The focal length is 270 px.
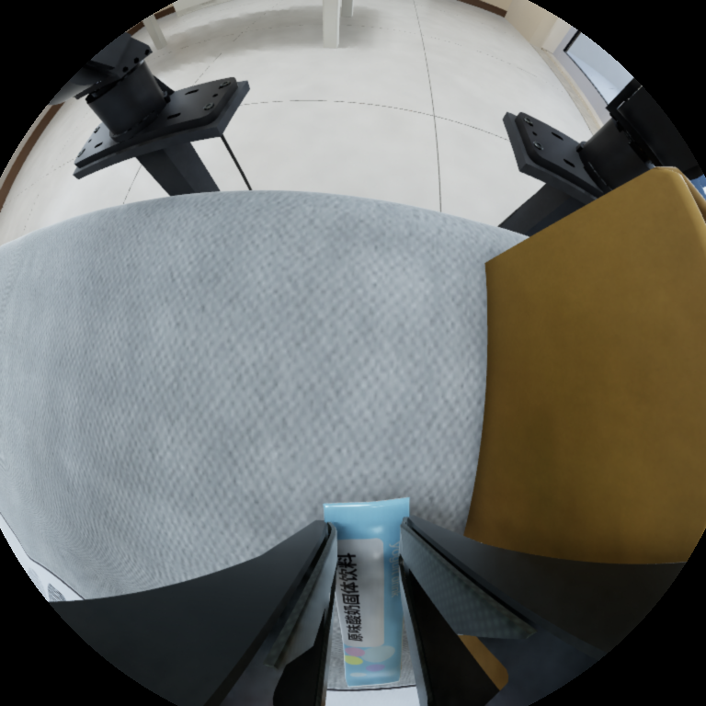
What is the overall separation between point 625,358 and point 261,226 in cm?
16.9

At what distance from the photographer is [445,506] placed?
0.13 m

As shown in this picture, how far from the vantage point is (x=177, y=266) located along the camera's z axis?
132 millimetres

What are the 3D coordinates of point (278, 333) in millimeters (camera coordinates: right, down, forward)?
(-37, -10, 131)

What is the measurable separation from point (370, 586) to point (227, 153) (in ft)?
2.47

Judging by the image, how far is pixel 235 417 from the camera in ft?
0.42

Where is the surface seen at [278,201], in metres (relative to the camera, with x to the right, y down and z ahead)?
(-0.045, -0.090, 0.140)

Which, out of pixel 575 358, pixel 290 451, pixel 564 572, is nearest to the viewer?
pixel 564 572

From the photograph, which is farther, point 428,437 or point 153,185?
point 153,185

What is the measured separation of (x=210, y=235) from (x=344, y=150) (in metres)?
0.53

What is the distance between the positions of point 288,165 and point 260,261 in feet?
1.68

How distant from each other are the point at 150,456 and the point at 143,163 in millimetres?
295

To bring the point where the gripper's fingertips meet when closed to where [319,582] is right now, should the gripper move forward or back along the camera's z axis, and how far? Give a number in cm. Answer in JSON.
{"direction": "back", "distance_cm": 3.6}

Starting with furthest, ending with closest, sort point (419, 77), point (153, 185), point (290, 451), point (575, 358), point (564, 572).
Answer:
point (419, 77), point (153, 185), point (290, 451), point (575, 358), point (564, 572)

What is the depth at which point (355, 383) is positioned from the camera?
130mm

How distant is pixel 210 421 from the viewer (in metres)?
0.13

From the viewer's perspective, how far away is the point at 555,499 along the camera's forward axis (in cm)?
6.3

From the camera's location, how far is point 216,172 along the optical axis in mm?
477

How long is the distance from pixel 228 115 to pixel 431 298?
0.23 meters

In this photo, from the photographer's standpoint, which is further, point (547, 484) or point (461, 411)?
point (461, 411)

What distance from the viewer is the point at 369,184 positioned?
1.609 ft

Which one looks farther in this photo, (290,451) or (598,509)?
(290,451)

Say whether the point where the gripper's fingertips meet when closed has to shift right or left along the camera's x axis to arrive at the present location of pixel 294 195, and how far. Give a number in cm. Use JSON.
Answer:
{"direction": "left", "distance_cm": 4.0}

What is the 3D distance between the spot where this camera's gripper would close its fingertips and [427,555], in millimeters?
35

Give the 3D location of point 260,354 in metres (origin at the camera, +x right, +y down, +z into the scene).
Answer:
(-0.046, 0.001, 0.130)

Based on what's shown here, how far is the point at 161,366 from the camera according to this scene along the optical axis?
0.418ft

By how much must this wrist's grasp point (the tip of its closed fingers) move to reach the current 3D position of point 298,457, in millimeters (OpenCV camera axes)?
(-31, -1, 63)
